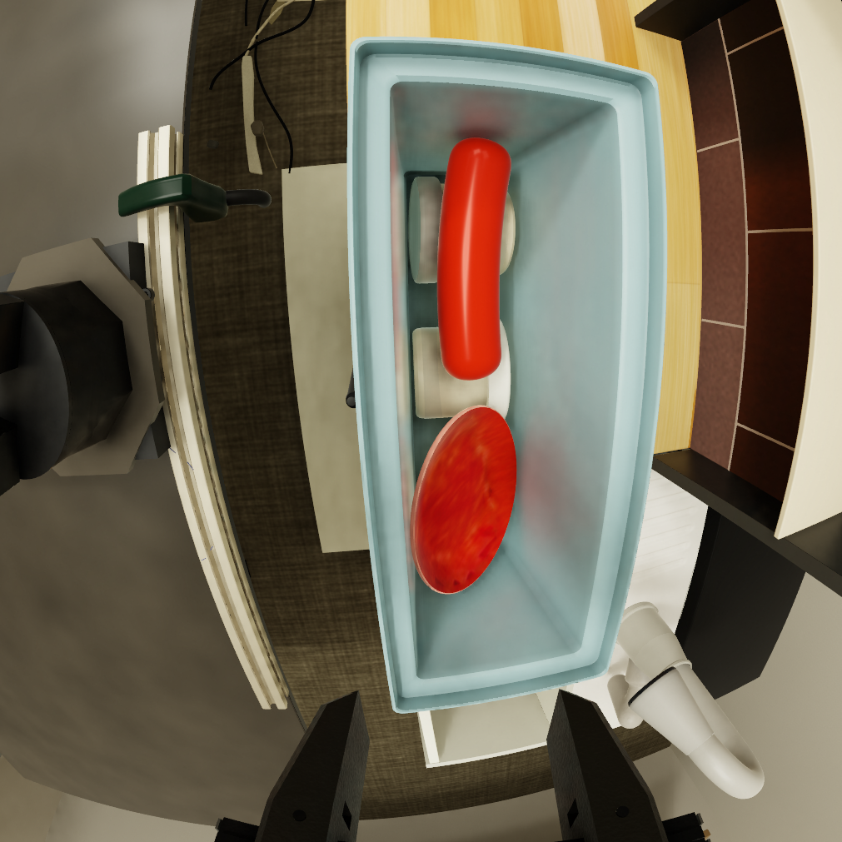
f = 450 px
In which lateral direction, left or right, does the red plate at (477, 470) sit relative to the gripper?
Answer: Right.
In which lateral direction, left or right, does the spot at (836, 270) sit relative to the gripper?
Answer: Right.
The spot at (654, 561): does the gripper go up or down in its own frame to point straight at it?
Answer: Down.
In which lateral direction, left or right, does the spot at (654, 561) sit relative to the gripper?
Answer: Right.
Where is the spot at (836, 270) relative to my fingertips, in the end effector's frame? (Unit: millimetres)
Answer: Right by 185 millimetres; up by 126 millimetres; forward by 96 millimetres.
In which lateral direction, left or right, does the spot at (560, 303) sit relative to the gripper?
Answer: Right.
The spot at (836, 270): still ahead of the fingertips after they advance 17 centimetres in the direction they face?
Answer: Nope.
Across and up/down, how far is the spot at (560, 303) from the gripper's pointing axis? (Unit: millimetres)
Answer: Right by 46 millimetres; up by 97 millimetres.
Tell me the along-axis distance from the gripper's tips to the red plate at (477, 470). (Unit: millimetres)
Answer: 147 millimetres.
